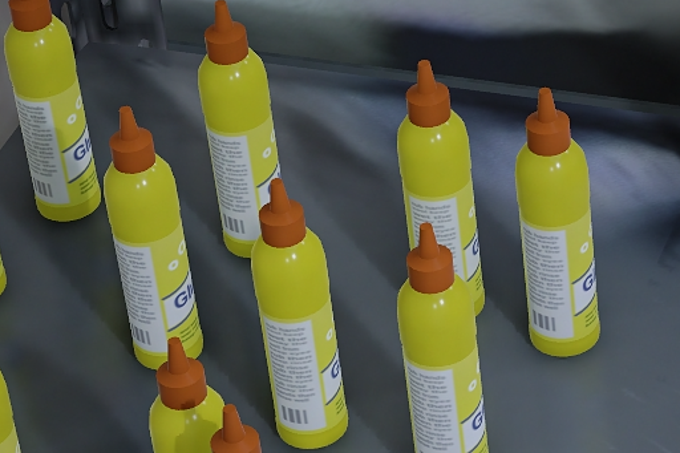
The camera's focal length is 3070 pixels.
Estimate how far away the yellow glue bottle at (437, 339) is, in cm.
107.9
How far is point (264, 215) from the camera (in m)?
1.11
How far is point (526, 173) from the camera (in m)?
1.14
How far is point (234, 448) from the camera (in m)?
1.01
